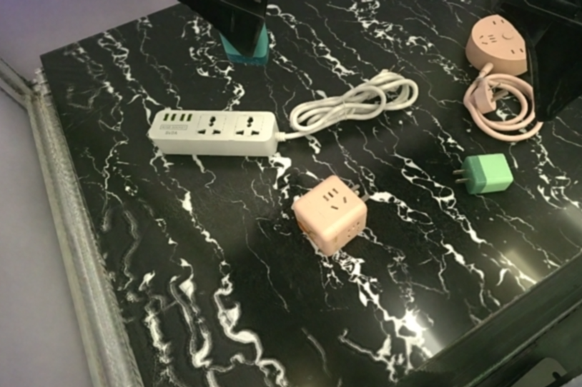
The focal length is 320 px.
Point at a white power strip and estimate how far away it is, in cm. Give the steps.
Location: (190, 130)
Edge pixels: (148, 132), (284, 134)
Apparent size = √((284 − 148)² + (134 − 132)²) = 136 px
Physical size ≈ 17.2 cm
Depth = focal length × physical size / apparent size = 320 × 17.2 / 136 = 40.5 cm
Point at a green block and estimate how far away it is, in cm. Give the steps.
Location: (479, 170)
Edge pixels: (480, 154), (484, 192)
Apparent size = √((484 − 480)² + (192 − 154)²) = 38 px
Physical size ≈ 4.5 cm
Depth = focal length × physical size / apparent size = 320 × 4.5 / 38 = 37.9 cm
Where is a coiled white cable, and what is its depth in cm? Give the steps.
Location: (380, 81)
Edge pixels: (295, 129), (413, 80)
Apparent size = √((413 − 295)² + (129 − 80)²) = 128 px
Physical size ≈ 16.6 cm
Depth = focal length × physical size / apparent size = 320 × 16.6 / 128 = 41.5 cm
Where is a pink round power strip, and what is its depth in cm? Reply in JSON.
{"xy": [498, 39], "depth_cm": 46.4}
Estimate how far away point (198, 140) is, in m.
0.405
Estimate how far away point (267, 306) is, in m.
0.343
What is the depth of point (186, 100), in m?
0.477
